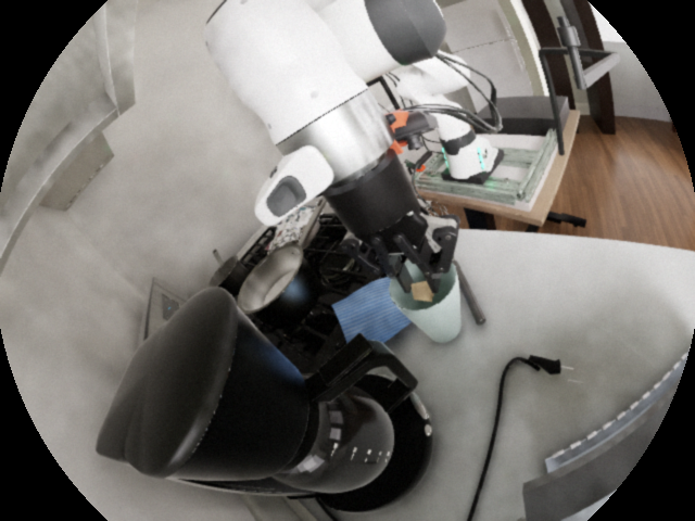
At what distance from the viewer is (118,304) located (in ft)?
1.61

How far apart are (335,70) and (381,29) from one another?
0.07 m

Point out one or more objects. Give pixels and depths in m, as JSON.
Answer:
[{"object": "coffee jug", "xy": [342, 446], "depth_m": 0.169}, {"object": "silver whisk", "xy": [475, 312], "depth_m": 0.330}, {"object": "pan", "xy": [272, 271], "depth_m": 0.599}, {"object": "black coffee maker", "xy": [197, 423], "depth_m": 0.077}, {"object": "stove grates", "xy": [324, 356], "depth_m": 0.413}]

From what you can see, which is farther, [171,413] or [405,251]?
[405,251]

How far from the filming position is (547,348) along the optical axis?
0.24 m

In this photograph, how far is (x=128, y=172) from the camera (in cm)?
68.6

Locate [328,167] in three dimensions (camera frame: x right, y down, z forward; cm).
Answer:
(-1.3, -6.3, 15.7)

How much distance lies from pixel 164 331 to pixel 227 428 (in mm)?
110

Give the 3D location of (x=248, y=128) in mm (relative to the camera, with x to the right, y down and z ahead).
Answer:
(-497, -660, 1028)

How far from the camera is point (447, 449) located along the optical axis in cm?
22.8

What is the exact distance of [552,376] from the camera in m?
0.21

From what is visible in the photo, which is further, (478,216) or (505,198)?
(478,216)

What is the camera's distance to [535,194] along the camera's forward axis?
0.58 meters

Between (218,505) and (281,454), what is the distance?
0.773ft

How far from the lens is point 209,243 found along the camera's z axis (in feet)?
3.24

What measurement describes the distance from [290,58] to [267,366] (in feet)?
0.63

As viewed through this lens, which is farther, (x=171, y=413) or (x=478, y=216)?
(x=478, y=216)

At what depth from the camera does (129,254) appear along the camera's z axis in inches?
29.09
